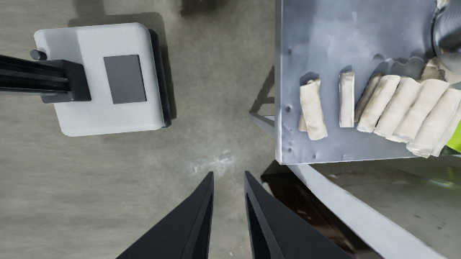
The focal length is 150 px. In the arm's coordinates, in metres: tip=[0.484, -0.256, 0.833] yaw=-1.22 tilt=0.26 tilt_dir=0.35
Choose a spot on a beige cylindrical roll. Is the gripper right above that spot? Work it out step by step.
Beige cylindrical roll: at (437, 123)
Going straight down, the gripper lands at: (226, 110)
Gap right in the image: about 0.323 m
Gap up in the image: about 0.024 m, after correcting for the viewing angle (in raw pixels, the point is below the landing spot)
Image right, in the arm's axes = (cos(yaw), sin(yaw)) = (cos(-1.22), sin(-1.22)) = (0.344, -0.939)
Image up, in the arm's axes = (-sin(yaw), cos(yaw)) = (0.939, 0.344)
Move = gap right * image right + gap up * image up = 0.323 * (0.344, -0.939) + 0.024 * (0.939, 0.344) = (0.134, -0.295) m
Goal = tip + move = (0.484, -0.256) + (0.134, -0.295) = (0.618, -0.551) m
Length of the move = sqrt(0.134^2 + (-0.295)^2) = 0.324 m
Lined up (within 0.02 m)? 0.324 >= 0.02, so no
